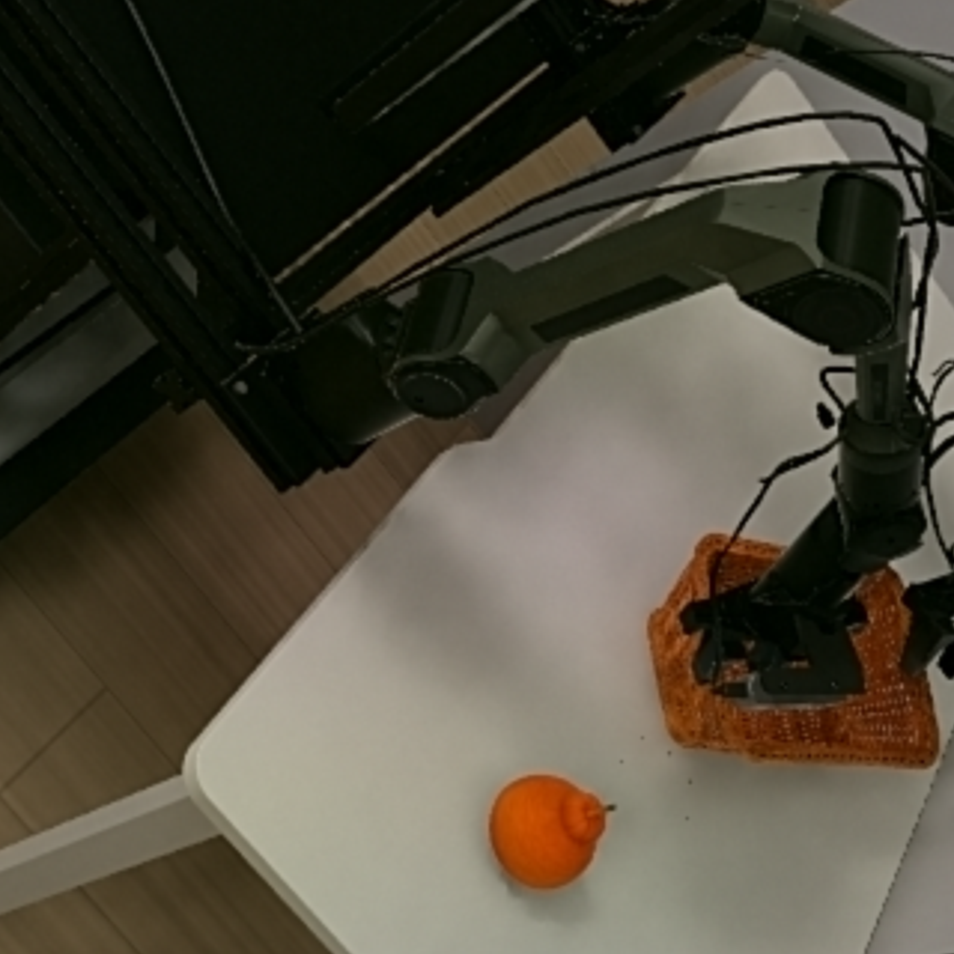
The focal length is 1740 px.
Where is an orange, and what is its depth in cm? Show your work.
Location: (541, 851)
Opposite edges: (518, 882), (568, 781)
Size in the image = √((568 - 518)² + (882 - 781)²) = 113 px
Actual size ≈ 8.3 cm
Distance from the camera = focal length × actual size / size in the image = 1740 × 8.3 / 113 = 127.8 cm
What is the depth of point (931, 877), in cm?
160.7
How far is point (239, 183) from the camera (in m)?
1.34
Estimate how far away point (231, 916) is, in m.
2.01
